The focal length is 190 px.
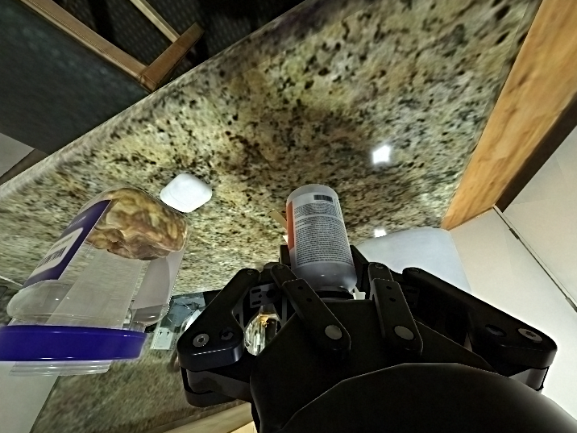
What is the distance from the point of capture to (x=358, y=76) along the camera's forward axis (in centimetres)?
14.7

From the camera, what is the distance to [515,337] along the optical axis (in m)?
0.076

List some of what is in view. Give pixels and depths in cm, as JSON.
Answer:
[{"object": "bottle", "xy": [319, 218], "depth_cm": 15.0}, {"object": "clear jar", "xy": [89, 275], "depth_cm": 16.7}]

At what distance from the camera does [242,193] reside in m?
0.250

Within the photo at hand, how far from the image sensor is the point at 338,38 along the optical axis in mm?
128

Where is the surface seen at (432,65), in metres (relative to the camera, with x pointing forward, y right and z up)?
(0.144, 0.103, 0.110)

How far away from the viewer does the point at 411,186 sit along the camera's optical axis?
0.820ft

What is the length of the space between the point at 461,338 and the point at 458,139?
18.4cm

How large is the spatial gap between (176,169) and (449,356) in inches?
9.97

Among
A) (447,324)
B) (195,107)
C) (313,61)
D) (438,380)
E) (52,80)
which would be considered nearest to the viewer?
(438,380)

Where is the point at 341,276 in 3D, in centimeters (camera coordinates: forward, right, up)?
(12.8, 3.3, -3.9)

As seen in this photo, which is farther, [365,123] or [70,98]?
[70,98]

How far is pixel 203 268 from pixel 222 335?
0.441 m

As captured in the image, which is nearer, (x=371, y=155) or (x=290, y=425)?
(x=290, y=425)

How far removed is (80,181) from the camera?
221 millimetres

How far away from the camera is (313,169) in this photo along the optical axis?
221mm

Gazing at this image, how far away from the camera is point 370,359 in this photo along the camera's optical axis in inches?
2.71

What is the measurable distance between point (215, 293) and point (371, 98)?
2.335 ft
